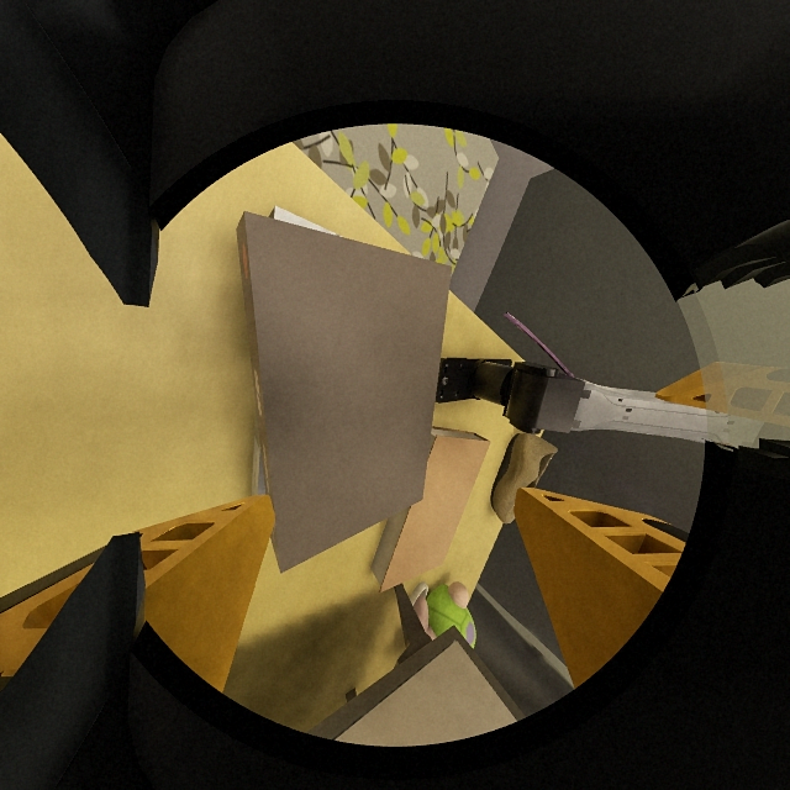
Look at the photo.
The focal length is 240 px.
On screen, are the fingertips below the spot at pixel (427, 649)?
No
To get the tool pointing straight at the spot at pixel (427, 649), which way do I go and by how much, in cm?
4.7 cm to the right, 37.9 cm down
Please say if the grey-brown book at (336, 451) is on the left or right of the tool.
Left
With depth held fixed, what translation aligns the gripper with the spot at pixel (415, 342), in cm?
2.1 cm to the right, 3.7 cm up
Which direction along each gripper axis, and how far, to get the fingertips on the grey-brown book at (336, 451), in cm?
4.9 cm to the left, 4.6 cm down, 10.0 cm forward
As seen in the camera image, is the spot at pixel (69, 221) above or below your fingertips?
Above
